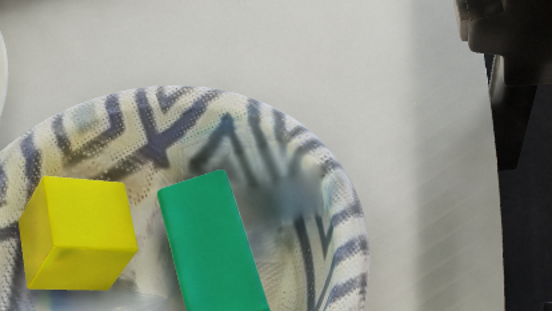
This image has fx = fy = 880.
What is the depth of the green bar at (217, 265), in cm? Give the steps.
True span ~ 2.7 cm
Edges: (177, 278), (253, 254)
Span in the image = sqrt((253 - 177)**2 + (278 - 254)**2) = 80 px
Distance from the camera = focal length * true span / span in the image = 880 * 2.7 / 80 = 29.7 cm
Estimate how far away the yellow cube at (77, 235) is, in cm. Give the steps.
True span ~ 4.1 cm
Edges: (77, 289), (79, 179)
Span in the image = sqrt((79 - 77)**2 + (289 - 179)**2) = 110 px
Distance from the camera = focal length * true span / span in the image = 880 * 4.1 / 110 = 32.8 cm
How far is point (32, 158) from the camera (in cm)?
32.7
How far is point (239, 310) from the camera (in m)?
0.289
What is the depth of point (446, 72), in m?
0.371
